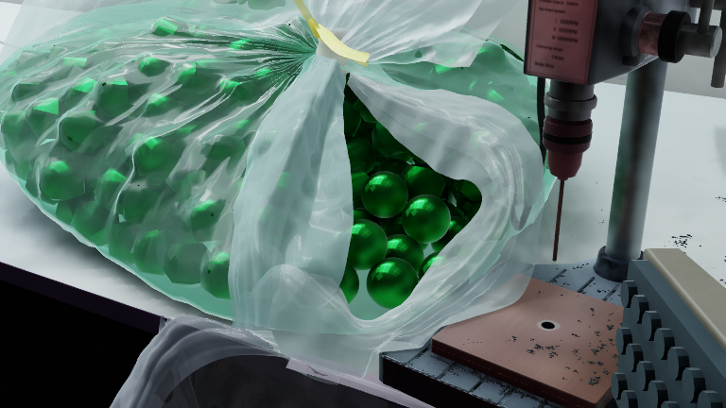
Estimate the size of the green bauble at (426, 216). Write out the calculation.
Physical size ≈ 3.8 cm
Edge pixels: (426, 194), (426, 243)
Size in the image = 243 - 194 = 49 px
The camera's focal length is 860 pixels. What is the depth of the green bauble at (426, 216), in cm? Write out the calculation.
Depth = focal length * physical size / size in the image = 860 * 3.8 / 49 = 66.7 cm
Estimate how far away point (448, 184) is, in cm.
74.3
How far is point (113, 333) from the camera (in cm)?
184.2
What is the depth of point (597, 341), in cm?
53.1
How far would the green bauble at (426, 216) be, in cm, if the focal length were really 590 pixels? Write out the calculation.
Depth = focal length * physical size / size in the image = 590 * 3.8 / 49 = 45.8 cm
